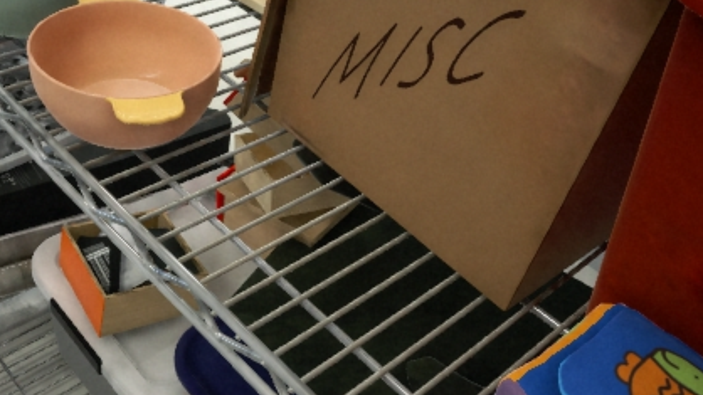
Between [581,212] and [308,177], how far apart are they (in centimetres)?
51.2

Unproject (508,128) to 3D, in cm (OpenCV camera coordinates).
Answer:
(7.6, -3.4, 38.8)

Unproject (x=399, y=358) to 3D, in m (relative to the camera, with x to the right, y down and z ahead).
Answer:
(0.024, 0.081, 0.392)

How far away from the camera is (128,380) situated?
82.3 centimetres

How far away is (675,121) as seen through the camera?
11.55 inches

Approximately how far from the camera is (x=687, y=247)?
0.315 m

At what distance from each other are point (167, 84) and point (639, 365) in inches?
14.06

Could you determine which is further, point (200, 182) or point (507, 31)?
point (200, 182)

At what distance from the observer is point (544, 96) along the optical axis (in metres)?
0.367

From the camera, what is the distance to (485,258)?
1.402ft

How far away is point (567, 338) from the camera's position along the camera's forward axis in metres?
0.318

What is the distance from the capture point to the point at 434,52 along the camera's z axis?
0.405m

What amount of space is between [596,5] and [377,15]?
12.7 cm

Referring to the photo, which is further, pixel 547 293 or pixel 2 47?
pixel 2 47

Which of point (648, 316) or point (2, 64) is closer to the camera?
point (648, 316)

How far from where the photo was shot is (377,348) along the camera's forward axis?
33.17 inches

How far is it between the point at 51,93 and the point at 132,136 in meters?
0.052

